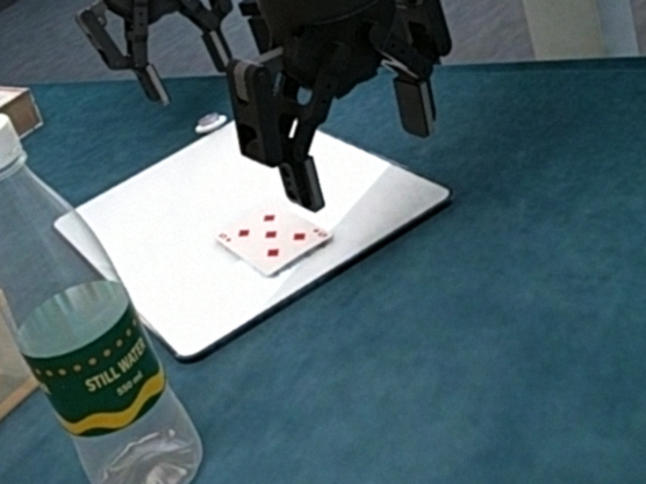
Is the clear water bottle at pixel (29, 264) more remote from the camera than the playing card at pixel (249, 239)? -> No.
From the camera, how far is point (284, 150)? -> 58.4cm.
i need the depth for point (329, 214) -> 74.4cm.
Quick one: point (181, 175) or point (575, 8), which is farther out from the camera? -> Point (575, 8).
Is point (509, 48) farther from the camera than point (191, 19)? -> Yes.
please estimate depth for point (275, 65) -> 56.4cm.
